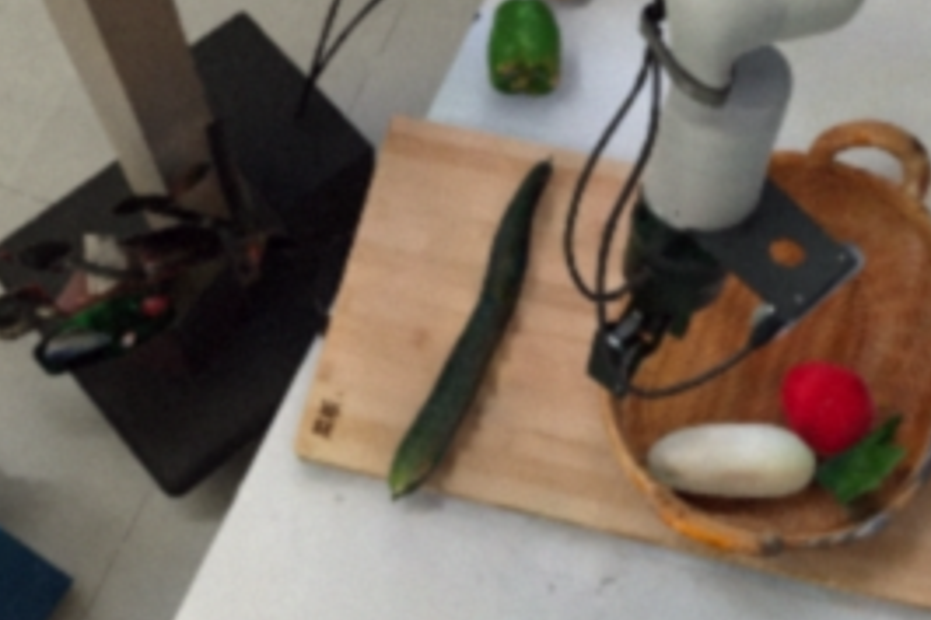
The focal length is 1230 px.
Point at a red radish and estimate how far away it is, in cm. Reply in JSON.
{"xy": [824, 415], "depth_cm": 101.3}
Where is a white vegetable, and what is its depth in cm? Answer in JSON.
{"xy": [726, 471], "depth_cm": 101.2}
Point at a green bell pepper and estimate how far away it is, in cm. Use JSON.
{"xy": [523, 64], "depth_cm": 118.8}
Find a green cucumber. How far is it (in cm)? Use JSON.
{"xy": [516, 239], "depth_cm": 112.1}
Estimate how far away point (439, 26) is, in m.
1.925
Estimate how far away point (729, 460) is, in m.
1.009
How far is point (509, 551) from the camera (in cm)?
107.8
